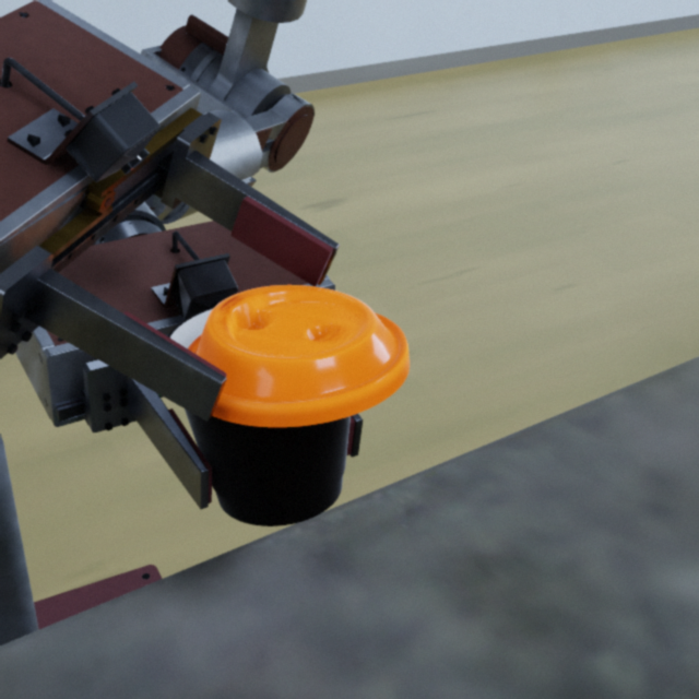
How far off is pixel (357, 548) from whoever took this picture, in inches?
Answer:
That's 20.6 inches.
Who's closer to the camera, pixel (26, 56) or pixel (380, 585)?
Answer:
Pixel (26, 56) is closest.
Between pixel (357, 548) and pixel (346, 332), how far is it, in inches?
Answer:
Straight line: 7.2 inches.
is pixel (230, 418) behind pixel (535, 513) depth-wise
Return a boolean.
Answer:
false
Give the depth of pixel (346, 332) relative to the camera. In inches, please.
Answer:
It's about 14.9 inches away.
Tell me the distance from the viewpoint to pixel (116, 109). In inches, please.
Answer:
Its depth is about 13.7 inches.
